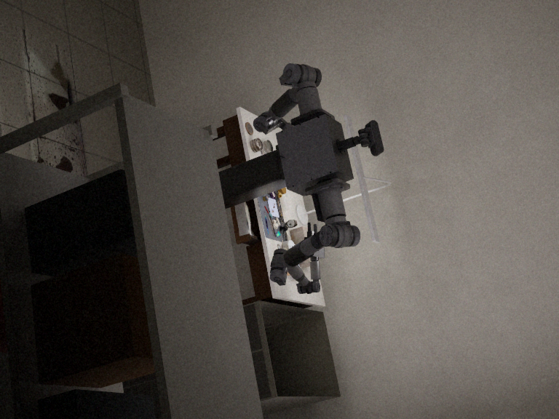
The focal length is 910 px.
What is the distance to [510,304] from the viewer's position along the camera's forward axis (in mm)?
4607

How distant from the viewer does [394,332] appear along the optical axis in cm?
487.5

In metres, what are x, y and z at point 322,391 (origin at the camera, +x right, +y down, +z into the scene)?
(0.225, 0.961, 4.820)

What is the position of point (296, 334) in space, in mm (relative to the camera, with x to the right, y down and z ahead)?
(93, 676, 4951)

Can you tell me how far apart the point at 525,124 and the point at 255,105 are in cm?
165.3

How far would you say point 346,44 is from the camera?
17.477 ft

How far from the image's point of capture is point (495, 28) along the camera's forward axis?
193.03 inches

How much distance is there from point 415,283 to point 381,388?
58.7 cm

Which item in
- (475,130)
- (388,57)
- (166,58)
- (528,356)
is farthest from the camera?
(166,58)

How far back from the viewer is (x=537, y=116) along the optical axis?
185.41 inches

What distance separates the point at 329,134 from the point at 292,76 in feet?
1.148

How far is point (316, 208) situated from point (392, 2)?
5.813ft

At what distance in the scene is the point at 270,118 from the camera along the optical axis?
4438 millimetres

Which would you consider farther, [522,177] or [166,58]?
[166,58]

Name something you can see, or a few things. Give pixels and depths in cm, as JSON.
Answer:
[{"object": "grey work mat", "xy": [271, 236], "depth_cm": 458.0}]

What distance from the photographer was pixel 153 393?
449.3cm

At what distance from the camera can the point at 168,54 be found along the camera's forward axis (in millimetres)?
5951

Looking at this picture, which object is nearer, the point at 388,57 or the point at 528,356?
the point at 528,356
